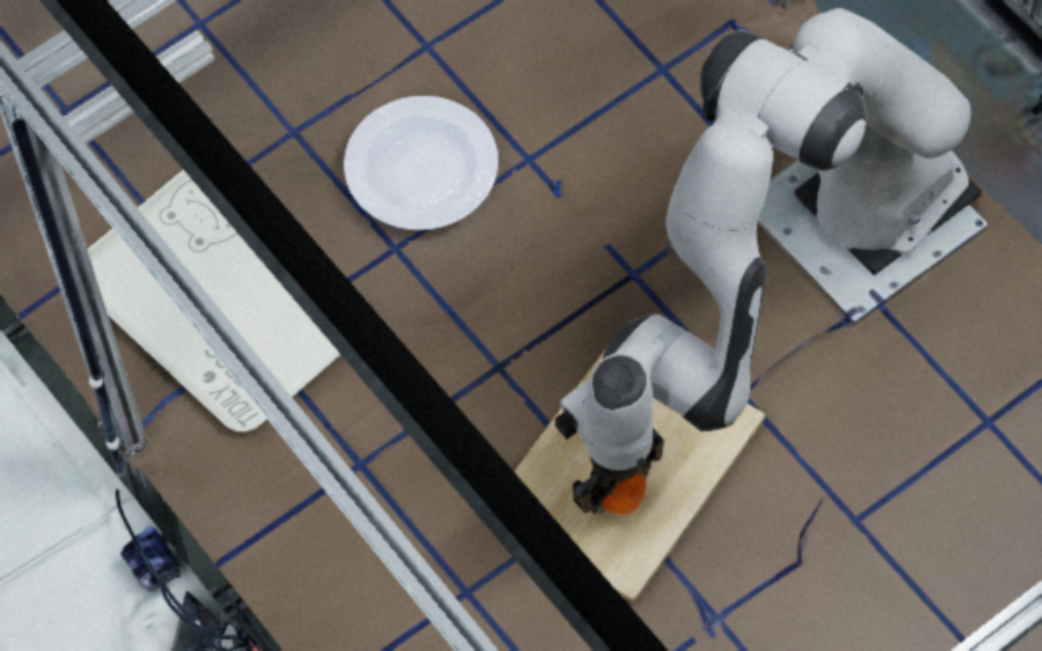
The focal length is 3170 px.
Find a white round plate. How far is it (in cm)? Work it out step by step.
Position in the image: (396, 176)
Edges: (343, 162), (497, 162)
Apparent size = 497 - 343 = 154 px
Real size ≈ 22.0 cm
Depth = focal length × real size / apparent size = 3170 × 22.0 / 154 = 452.9 cm
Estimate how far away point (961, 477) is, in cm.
432.4
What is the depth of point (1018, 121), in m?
5.544
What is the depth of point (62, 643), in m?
4.333
